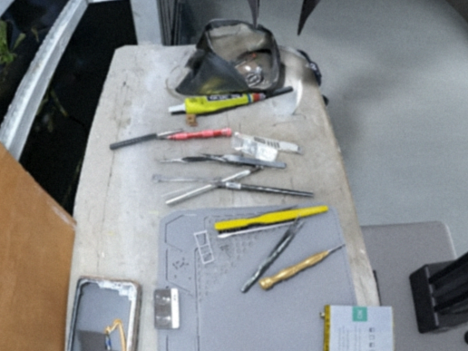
**What is the width of the translucent grey container at pixel column 225, row 34? Measure in mm.**
149 mm

**hey which is further back, the flat rectangular slab or the translucent grey container at pixel column 225, row 34**
the translucent grey container

